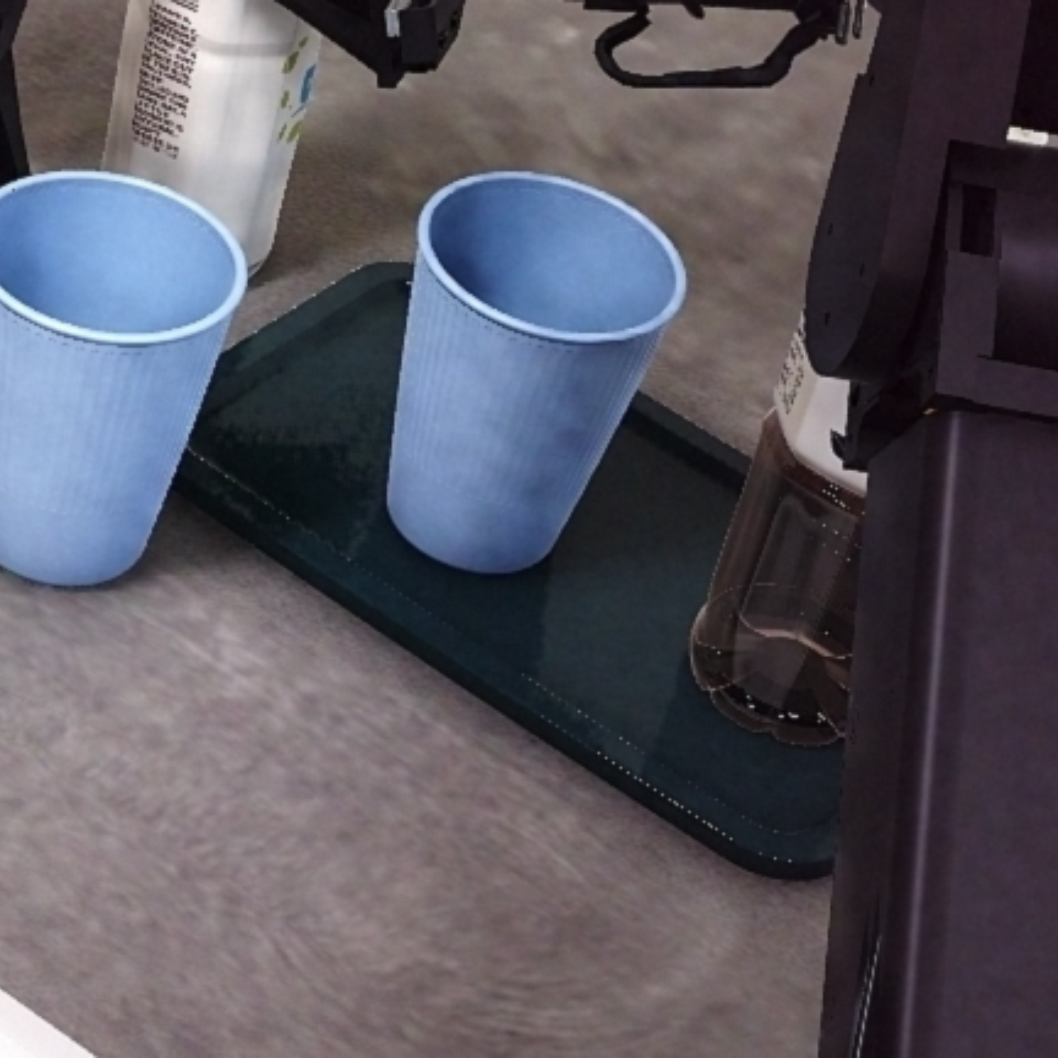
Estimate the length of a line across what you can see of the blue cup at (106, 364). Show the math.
Real span ~ 12.4 cm
Opposite edges: (106, 171), (106, 580)
Apparent span = 580 - 171 = 409 px
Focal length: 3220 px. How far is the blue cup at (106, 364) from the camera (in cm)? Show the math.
Distance from the camera = focal length * real span / apparent span = 3220 * 12.4 / 409 = 97.6 cm
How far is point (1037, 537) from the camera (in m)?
0.665
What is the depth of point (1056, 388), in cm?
66.9
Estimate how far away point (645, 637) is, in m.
1.005
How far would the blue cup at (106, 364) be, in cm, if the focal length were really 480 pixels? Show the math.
Distance from the camera = focal length * real span / apparent span = 480 * 12.4 / 409 = 14.6 cm
